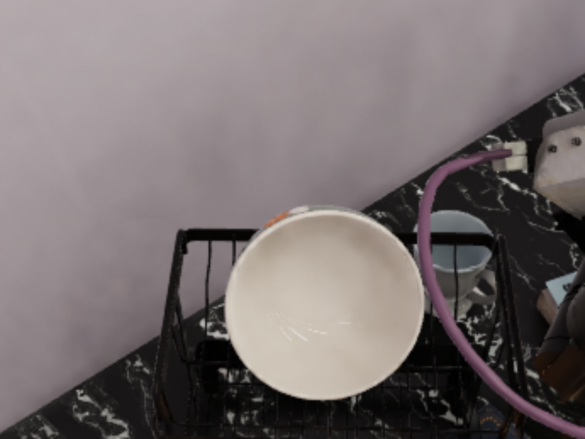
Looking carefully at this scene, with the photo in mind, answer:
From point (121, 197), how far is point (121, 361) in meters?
0.217

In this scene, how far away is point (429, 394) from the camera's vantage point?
39.43 inches

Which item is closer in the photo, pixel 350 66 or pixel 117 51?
pixel 117 51

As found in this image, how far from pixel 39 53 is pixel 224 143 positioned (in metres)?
0.256

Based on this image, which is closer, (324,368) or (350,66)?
(324,368)

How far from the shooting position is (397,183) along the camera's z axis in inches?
48.84

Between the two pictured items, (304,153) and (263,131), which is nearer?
(263,131)

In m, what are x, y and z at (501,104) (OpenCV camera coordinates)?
(0.283, -0.156, 1.298)

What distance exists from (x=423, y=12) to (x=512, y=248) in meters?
0.297

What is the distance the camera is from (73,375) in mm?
1025

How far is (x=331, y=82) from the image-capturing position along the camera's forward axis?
1.018 m

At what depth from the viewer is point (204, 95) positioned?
900 mm

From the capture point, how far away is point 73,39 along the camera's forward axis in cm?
76.1

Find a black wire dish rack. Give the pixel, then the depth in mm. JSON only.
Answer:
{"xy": [450, 360], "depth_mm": 975}

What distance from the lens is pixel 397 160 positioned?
1.205 metres

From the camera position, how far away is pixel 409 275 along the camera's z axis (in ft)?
2.465

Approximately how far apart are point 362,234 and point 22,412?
0.449 meters

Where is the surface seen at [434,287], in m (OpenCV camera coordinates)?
(0.079, 0.037, 0.530)
